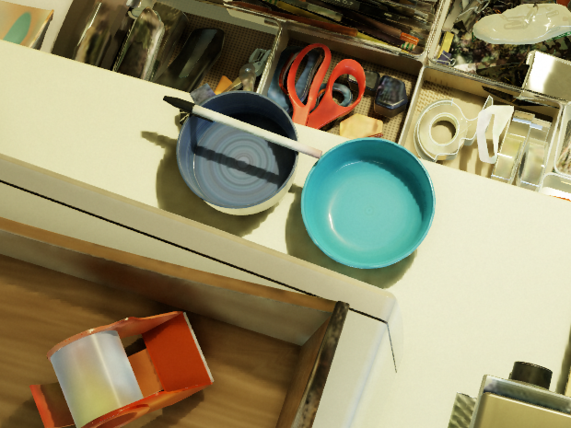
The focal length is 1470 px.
Q: Hey, how wide's the packing tape holder located at (90, 381), in mm?
A: 66 mm
Q: Please, the length of the packing tape holder located at (90, 381), in mm?
A: 109 mm
Q: What's the camera's distance to the packing tape holder located at (90, 381), in mm?
A: 914 mm
